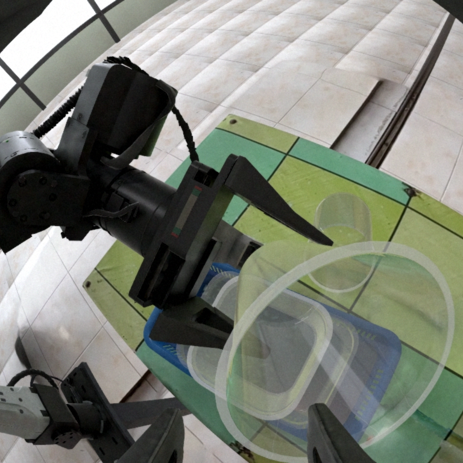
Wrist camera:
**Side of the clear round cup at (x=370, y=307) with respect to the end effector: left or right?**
right

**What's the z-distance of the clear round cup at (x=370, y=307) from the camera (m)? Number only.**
0.158

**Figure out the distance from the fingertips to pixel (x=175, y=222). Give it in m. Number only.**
0.119

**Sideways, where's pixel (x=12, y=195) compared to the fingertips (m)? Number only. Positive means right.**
-0.135

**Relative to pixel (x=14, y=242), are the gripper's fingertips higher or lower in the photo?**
lower

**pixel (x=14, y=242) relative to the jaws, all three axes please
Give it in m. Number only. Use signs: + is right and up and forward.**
-0.150, 0.035, 0.076

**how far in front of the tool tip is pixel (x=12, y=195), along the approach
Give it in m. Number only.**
0.068

